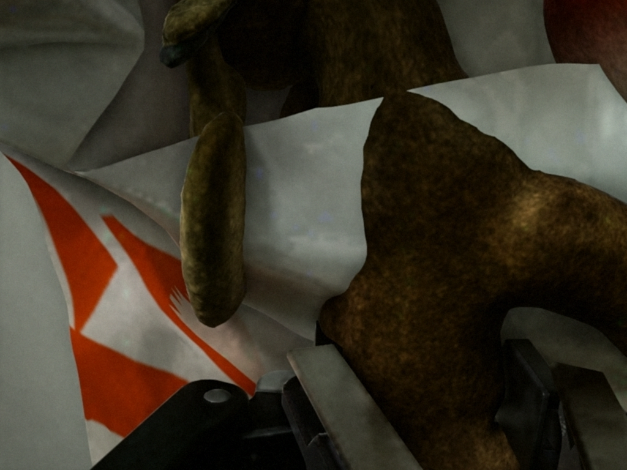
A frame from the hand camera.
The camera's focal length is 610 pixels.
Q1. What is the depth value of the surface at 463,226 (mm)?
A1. 131

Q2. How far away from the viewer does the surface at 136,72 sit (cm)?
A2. 14.2

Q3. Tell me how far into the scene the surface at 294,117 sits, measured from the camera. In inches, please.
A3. 5.0

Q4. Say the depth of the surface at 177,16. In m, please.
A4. 0.108

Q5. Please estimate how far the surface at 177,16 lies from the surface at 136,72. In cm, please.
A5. 3.8

